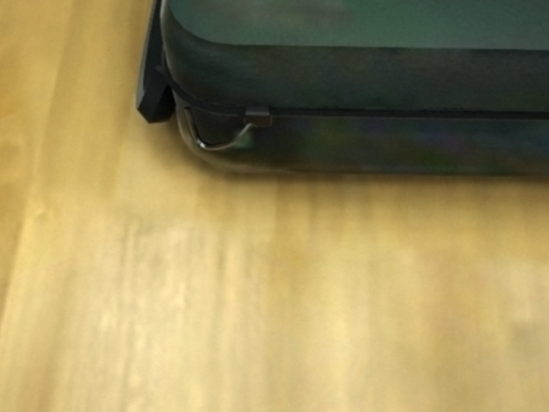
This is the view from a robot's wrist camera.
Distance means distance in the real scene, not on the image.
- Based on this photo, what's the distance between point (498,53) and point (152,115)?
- 4 inches
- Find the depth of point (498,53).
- 9 inches
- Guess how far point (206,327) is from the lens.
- 10 inches
